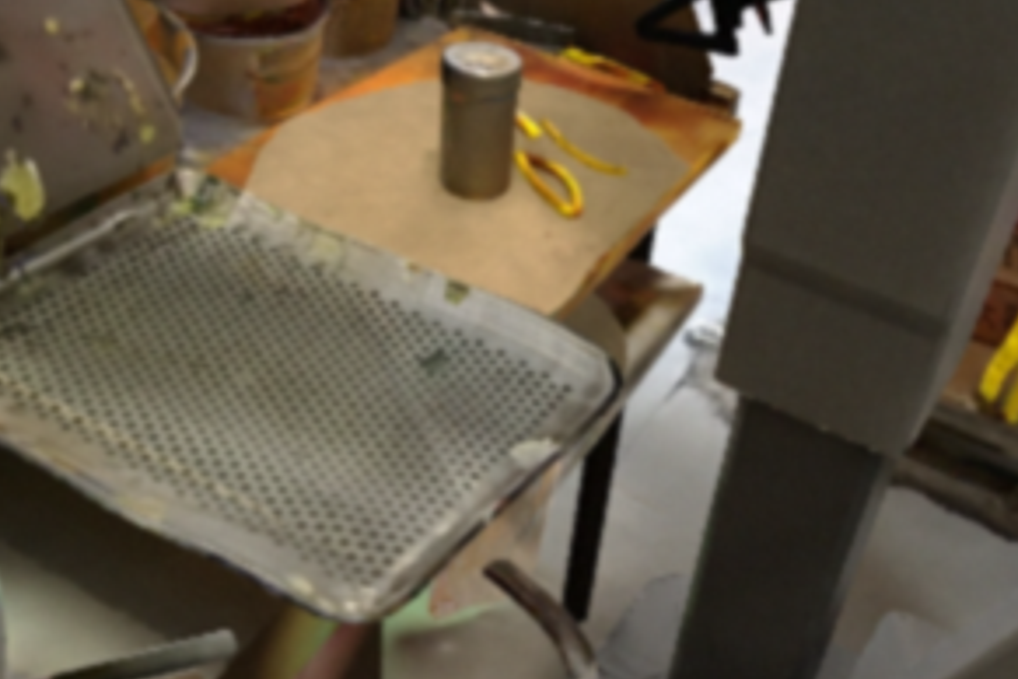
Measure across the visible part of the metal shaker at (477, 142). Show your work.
True size: about 12.7 cm
Opposite edges: (476, 202), (481, 42)
Size in the image = sqrt((481 - 476)^2 + (202 - 42)^2) = 160 px
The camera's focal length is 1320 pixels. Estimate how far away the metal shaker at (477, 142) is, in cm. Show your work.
Depth = focal length * true size / size in the image = 1320 * 12.7 / 160 = 104.8 cm
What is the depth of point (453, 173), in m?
1.103
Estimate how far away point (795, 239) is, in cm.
87.7
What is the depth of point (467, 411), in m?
0.860
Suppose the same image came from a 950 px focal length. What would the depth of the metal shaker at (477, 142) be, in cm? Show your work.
Depth = focal length * true size / size in the image = 950 * 12.7 / 160 = 75.4 cm
